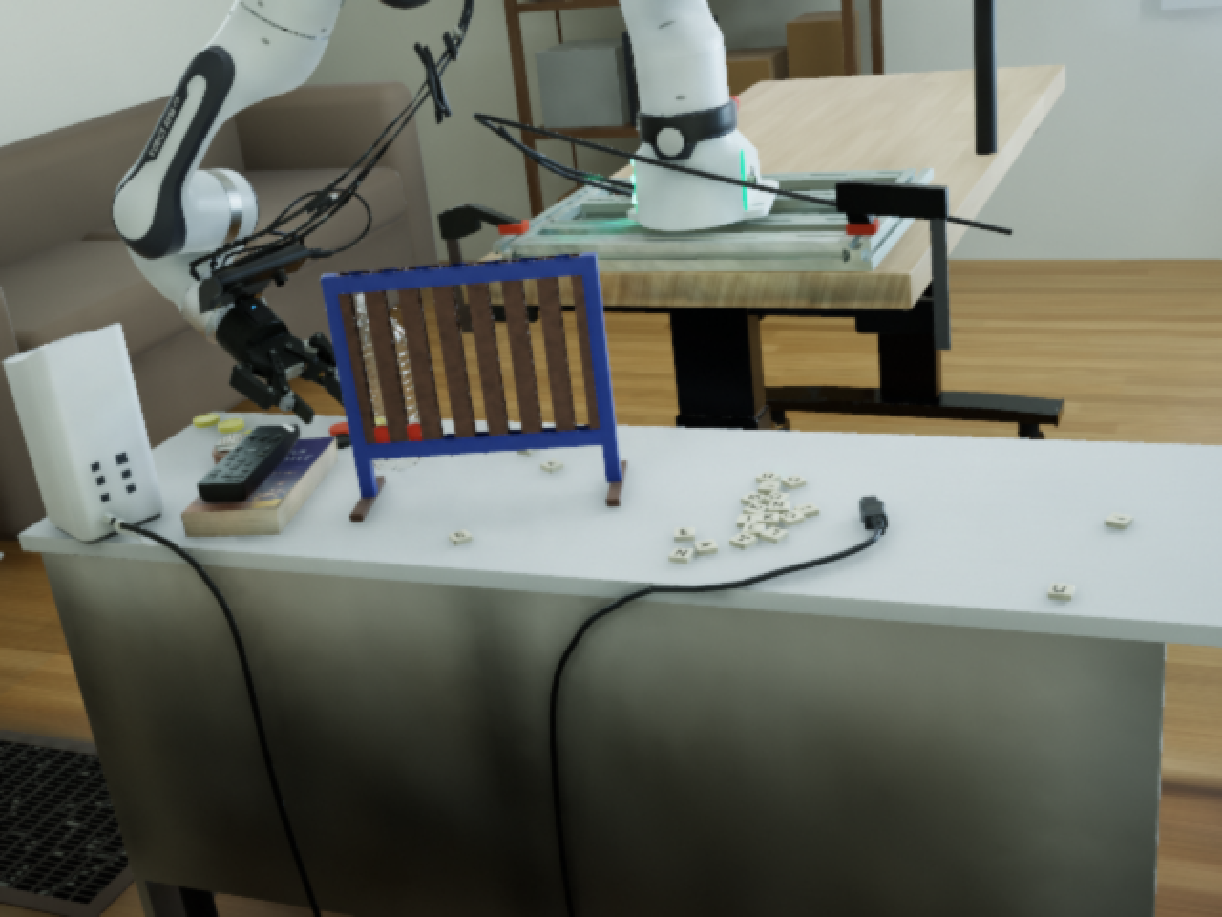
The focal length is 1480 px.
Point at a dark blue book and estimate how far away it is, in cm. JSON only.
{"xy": [304, 461], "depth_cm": 160.2}
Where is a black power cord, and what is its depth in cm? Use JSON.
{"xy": [877, 512], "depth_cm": 135.9}
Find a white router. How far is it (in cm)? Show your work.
Location: (69, 447)
Edges: (30, 454), (143, 422)
Apparent span = sqrt((143 - 30)**2 + (454 - 422)**2) = 117 px
Actual span ~ 12.1 cm
Depth = focal length * actual span / apparent span = 1480 * 12.1 / 117 = 153.1 cm
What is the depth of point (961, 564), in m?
1.286
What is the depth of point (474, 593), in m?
1.398
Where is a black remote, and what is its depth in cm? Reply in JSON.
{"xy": [237, 470], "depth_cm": 153.0}
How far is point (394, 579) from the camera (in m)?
1.420
